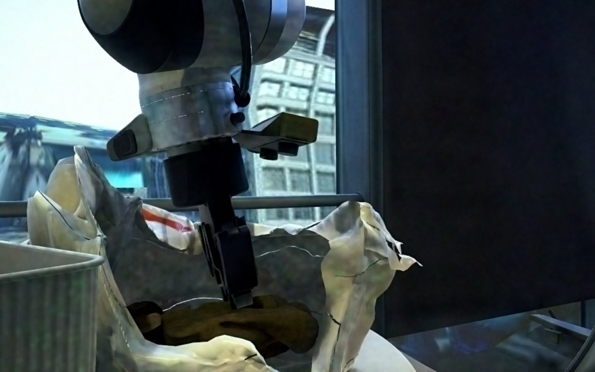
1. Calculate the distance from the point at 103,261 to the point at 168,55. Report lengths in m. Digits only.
0.139
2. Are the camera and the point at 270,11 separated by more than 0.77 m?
No
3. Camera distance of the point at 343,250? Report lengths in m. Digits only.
0.439
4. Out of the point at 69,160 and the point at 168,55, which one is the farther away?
point at 69,160
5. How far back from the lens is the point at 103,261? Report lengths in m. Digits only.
0.288
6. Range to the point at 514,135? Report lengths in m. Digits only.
2.002
